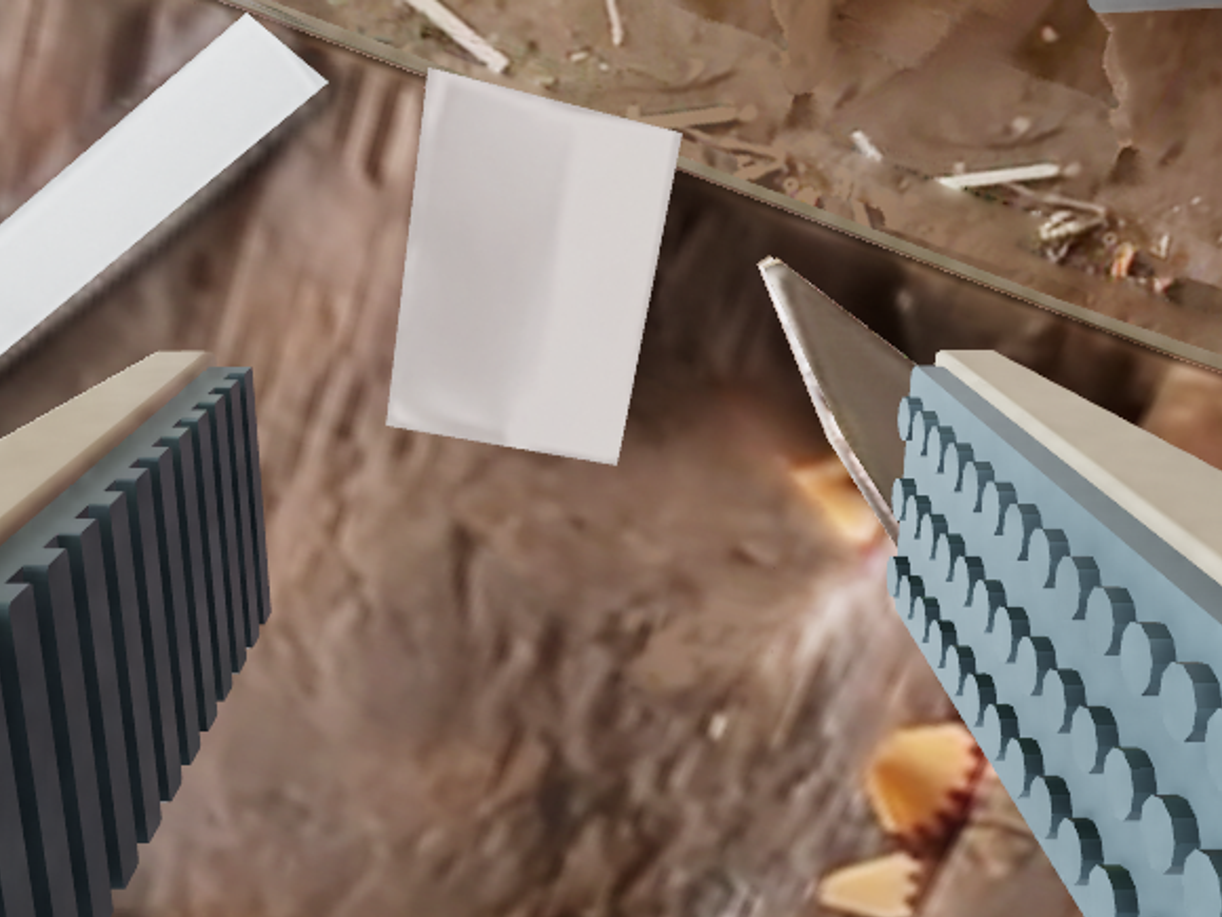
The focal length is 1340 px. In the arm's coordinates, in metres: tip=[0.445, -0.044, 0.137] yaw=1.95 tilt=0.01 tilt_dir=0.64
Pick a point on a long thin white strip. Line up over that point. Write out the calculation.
Long thin white strip: at (230, 91)
Going straight down, the gripper lands at: (571, 337)
Offset right in the picture ≈ -0.037 m
Offset up in the picture ≈ 0.027 m
Picture right, in the arm's axes = (cos(yaw), sin(yaw)) = (cos(1.95), sin(1.95)) = (-0.370, 0.929)
Picture up, in the arm's axes = (-sin(yaw), cos(yaw)) = (-0.929, -0.370)
Move = offset right × picture right + offset up × picture up = -0.037 × (-0.370, 0.929) + 0.027 × (-0.929, -0.370) = (-0.011, -0.044) m
New position = tip + move = (0.445, -0.044) + (-0.011, -0.044) = (0.434, -0.088) m
Distance to move = √((-0.011)² + (-0.044)²) = 0.045 m
Lined up already (within 0.02 m)? 0.045 ≥ 0.02, so no
